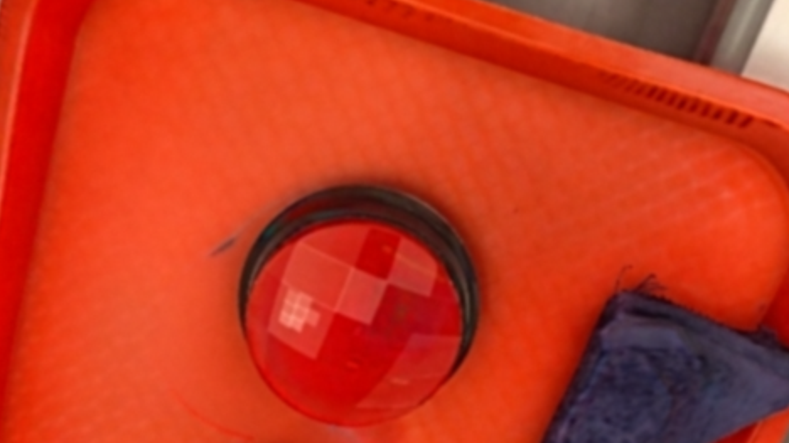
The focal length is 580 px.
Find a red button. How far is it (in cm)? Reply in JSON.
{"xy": [341, 272], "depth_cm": 18.0}
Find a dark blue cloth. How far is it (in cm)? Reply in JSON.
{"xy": [658, 373], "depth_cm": 19.9}
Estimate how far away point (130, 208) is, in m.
0.216
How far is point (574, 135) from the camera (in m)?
0.202
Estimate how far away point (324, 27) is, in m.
0.199
